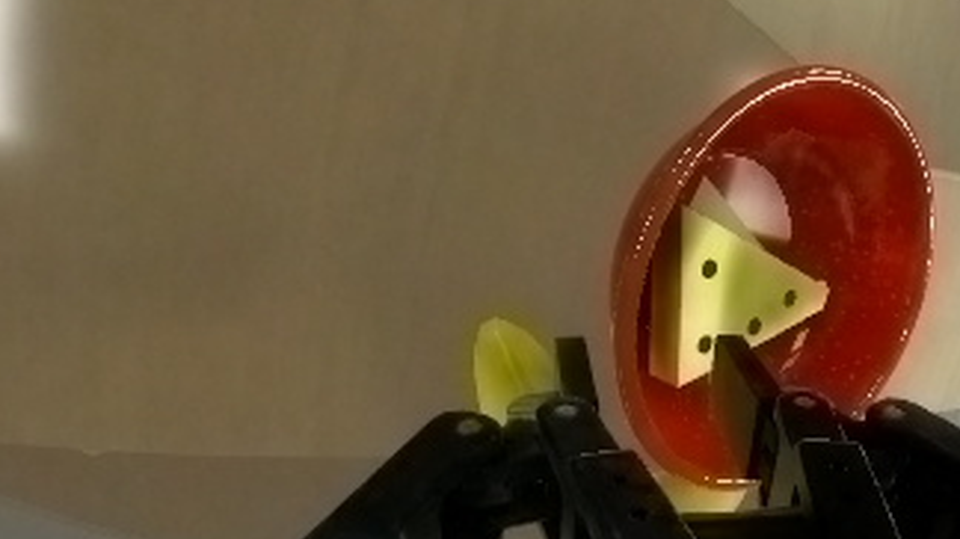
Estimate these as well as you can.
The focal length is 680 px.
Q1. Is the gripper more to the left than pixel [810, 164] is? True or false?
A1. true

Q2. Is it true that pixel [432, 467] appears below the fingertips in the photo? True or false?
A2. true

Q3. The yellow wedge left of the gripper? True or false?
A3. false

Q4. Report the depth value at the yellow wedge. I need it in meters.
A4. 0.236 metres

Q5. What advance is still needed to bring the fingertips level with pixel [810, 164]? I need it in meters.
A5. 0.106 metres

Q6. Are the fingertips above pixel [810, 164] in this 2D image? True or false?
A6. false

